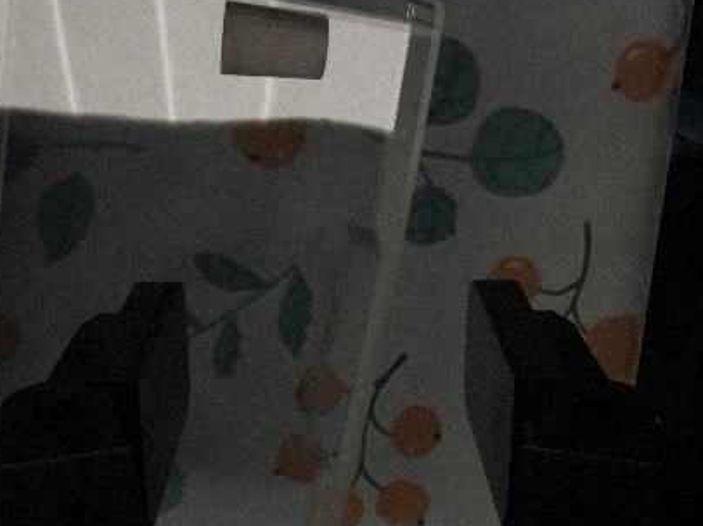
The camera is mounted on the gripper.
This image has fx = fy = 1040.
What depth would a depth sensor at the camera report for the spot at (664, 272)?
Around 69.6 cm.
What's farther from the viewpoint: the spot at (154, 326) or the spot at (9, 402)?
The spot at (154, 326).
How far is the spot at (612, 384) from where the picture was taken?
Around 11.6 cm.
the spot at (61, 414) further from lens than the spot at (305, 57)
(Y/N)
N.
